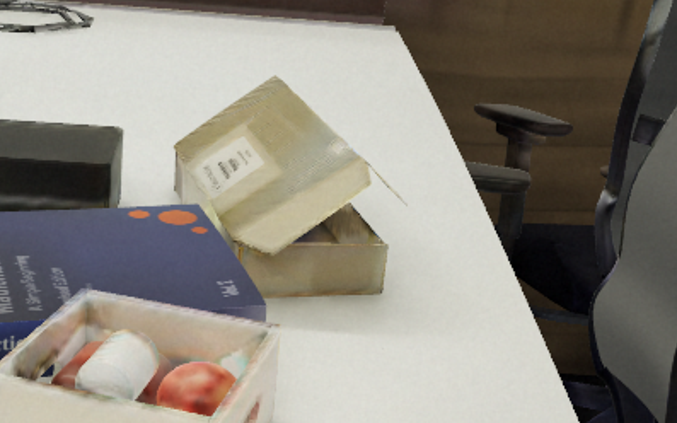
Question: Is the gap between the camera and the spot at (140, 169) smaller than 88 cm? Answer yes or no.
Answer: No

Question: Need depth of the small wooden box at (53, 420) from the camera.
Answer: 64.0 cm

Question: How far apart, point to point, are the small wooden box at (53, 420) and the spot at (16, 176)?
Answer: 39.0 cm

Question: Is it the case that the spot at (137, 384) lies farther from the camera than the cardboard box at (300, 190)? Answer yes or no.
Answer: No

